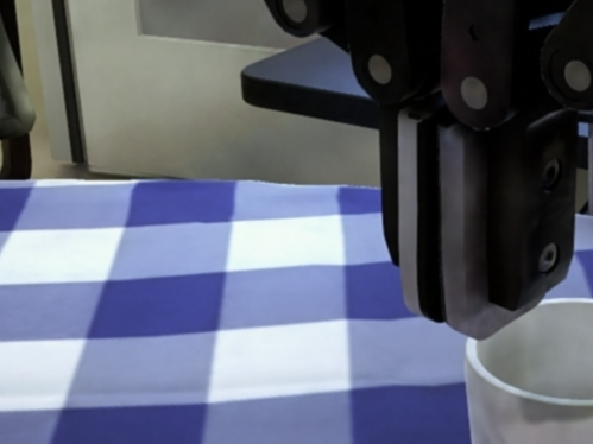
Tell me the distance from the viewpoint to the point at (409, 306). Tell me briefly. Answer: The point at (409, 306) sits about 222 mm away.
closer one? the point at (322, 80) / the point at (532, 128)
Tell me briefly. Answer: It looks like the point at (532, 128) is nearer.
the depth at the point at (221, 198)? Tell me briefly. Answer: 535 mm, roughly.
Less than 100 mm from the camera: is that where the point at (404, 21) is? Yes or no? Answer: No
